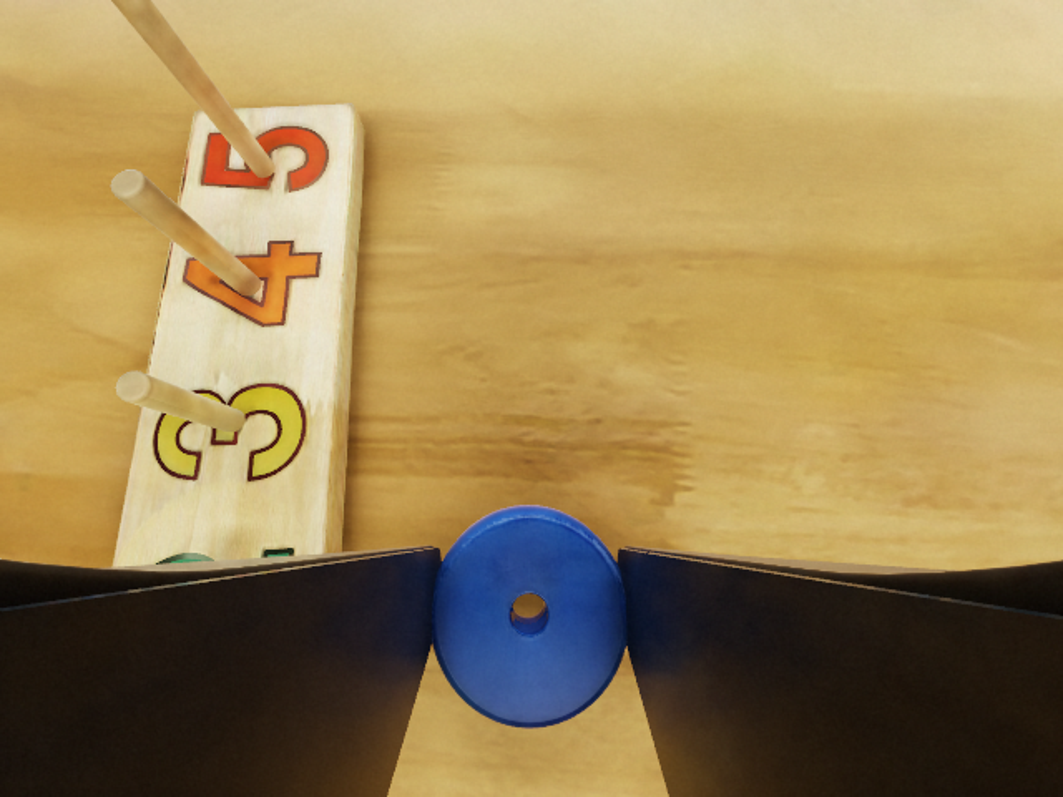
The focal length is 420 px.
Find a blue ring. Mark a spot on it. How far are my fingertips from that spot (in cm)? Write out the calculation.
Where the fingertips would meet: at (524, 566), depth: about 8.7 cm
Blue ring: at (512, 542), depth: about 8.1 cm
Ahead = object depth - fingertip depth = 8.1 - 8.7 = -0.6 cm
Right of the fingertips: about -0.2 cm
Down from the fingertips: about -0.7 cm
Total distance = sqrt(ahead^2 + right^2 + down^2) = sqrt((-0.6)^2 + (-0.2)^2 + (-0.7)^2) = 0.9 cm
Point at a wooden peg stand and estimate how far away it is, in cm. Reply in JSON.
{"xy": [289, 299], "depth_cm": 12.4}
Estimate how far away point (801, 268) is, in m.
0.138
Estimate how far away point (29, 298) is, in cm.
13.8
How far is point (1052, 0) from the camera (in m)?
0.165
